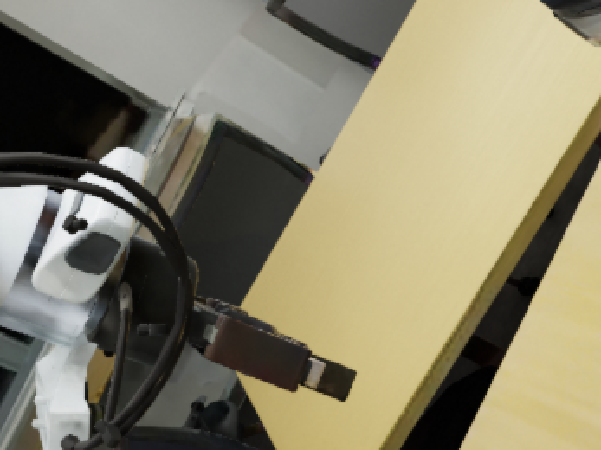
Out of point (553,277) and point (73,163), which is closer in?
point (73,163)

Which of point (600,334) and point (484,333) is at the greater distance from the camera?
point (484,333)

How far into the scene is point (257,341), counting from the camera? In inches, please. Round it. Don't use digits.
nineteen inches

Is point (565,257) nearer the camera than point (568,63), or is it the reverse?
point (565,257)

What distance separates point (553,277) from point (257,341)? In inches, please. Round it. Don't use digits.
twenty-five inches

